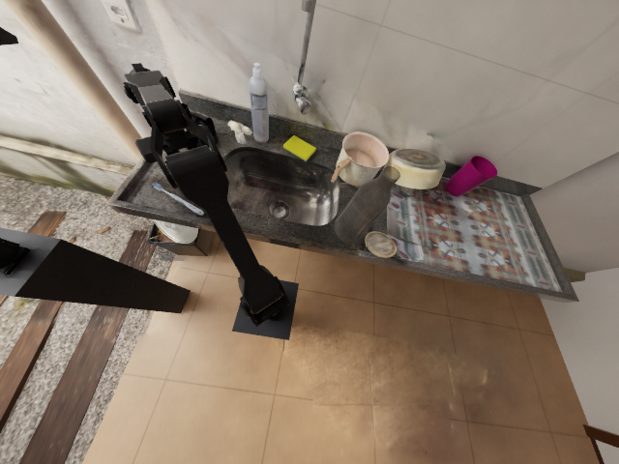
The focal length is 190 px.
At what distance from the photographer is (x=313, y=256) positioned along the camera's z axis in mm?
1468

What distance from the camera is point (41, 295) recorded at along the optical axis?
46.3cm

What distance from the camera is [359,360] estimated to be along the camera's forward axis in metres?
1.22

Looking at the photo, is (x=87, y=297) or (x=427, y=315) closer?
(x=87, y=297)

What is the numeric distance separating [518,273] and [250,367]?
1.34m

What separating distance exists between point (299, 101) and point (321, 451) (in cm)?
161.7

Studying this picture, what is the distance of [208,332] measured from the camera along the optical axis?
115.5cm

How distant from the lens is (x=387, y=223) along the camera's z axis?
0.65 meters

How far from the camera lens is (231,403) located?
40.65 inches

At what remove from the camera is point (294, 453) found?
98.7 centimetres

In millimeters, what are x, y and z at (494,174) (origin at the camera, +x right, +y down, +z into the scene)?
(671, -208, 690)

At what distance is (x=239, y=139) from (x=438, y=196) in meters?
0.82

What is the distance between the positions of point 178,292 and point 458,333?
74.96 inches

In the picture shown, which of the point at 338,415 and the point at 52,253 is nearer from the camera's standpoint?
the point at 52,253

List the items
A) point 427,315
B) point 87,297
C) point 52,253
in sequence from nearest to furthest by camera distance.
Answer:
point 52,253, point 87,297, point 427,315

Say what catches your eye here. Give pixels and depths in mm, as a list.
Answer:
- dark grey container (376,190): 417 mm
- magenta beaker (462,183): 730 mm
- cream pot (359,152): 739 mm
- patterned cloth (511,240): 740 mm
- chrome tap (304,92): 617 mm

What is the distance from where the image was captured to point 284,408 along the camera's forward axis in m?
1.06

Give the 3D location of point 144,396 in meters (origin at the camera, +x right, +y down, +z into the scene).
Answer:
(-0.858, 0.858, 0.991)
